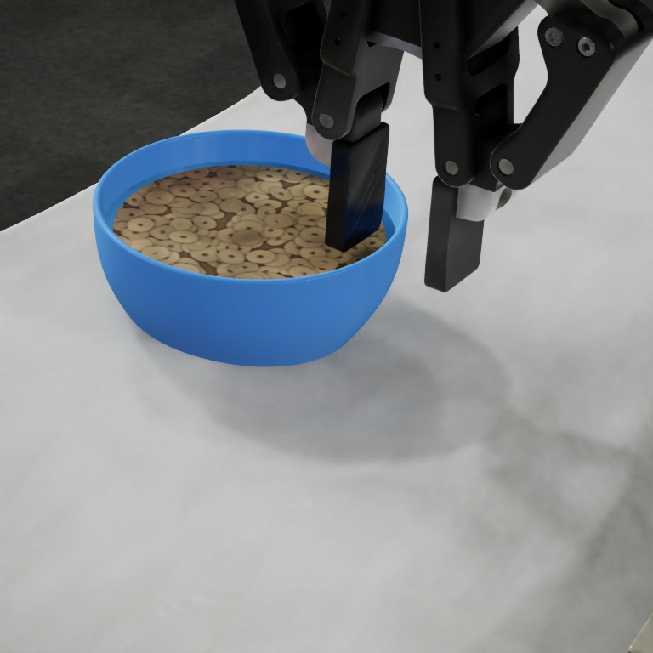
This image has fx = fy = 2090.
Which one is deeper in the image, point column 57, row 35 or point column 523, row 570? It would be point column 57, row 35.
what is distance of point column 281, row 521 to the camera 574 millimetres from the camera.
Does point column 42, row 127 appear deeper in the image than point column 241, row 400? yes
